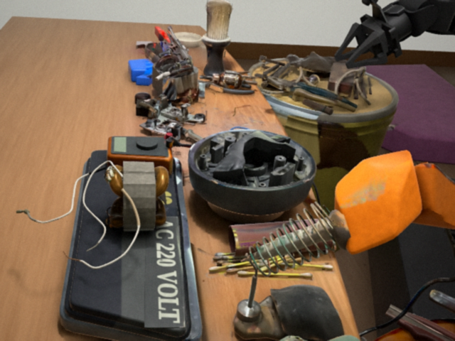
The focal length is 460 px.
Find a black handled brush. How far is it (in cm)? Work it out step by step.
Position in the image: (215, 47)
Edges: (202, 37), (230, 39)
Size in the image = sqrt((230 - 202)^2 + (39 - 37)^2) = 28 px
Real size ≈ 5.5 cm
Distance from the camera = focal length * real size / size in the image = 460 * 5.5 / 28 = 90.4 cm
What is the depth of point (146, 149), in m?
0.547
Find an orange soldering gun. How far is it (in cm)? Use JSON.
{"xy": [378, 180], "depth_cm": 34.3}
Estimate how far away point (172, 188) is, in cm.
52.9
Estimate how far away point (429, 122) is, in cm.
192.3
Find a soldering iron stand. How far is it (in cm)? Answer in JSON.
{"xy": [261, 326], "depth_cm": 39.7}
